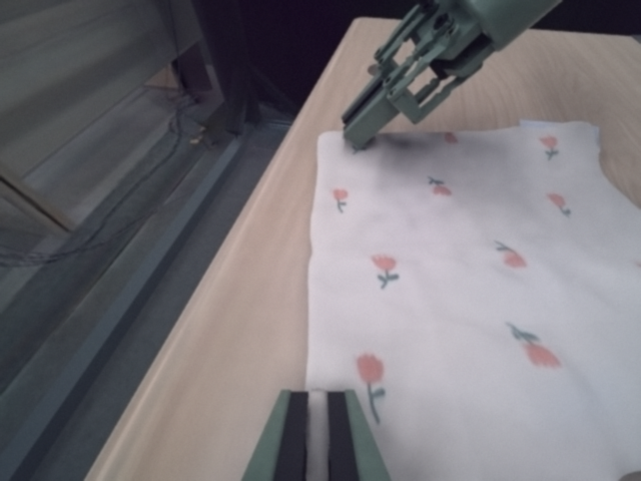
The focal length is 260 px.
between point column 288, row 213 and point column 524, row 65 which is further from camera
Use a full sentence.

Of the two, point column 288, row 213 and point column 524, row 65, the farther is point column 524, row 65.

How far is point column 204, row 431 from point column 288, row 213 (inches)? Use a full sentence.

The segment joining point column 204, row 431 and point column 288, row 213 has a length of 6.1 inches.

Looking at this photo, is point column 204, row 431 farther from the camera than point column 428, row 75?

Nope.

